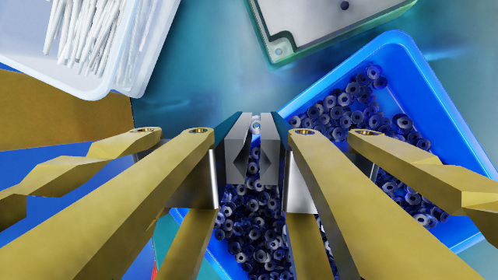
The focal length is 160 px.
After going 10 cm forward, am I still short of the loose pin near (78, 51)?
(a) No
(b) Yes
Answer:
a
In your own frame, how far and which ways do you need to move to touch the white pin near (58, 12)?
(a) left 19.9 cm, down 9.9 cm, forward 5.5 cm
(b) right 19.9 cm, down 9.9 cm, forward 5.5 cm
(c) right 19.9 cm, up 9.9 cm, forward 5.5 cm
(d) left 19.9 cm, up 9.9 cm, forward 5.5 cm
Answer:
d
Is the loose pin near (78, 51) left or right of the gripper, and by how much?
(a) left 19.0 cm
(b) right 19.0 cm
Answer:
a
